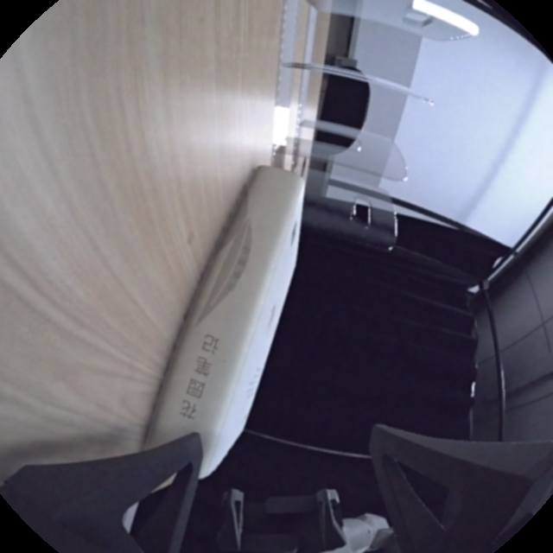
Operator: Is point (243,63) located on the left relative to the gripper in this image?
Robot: yes
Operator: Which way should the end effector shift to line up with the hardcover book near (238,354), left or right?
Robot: left
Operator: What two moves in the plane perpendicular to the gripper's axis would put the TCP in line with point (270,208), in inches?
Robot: 0.3 inches to the left, then 4.6 inches up
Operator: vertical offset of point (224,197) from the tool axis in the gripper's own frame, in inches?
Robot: 4.7 inches up
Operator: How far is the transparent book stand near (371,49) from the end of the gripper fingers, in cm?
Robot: 36.5 centimetres
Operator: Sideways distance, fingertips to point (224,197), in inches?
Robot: 1.4 inches to the left
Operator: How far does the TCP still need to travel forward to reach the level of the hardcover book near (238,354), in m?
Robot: 0.036 metres
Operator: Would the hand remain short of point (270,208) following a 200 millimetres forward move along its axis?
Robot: no
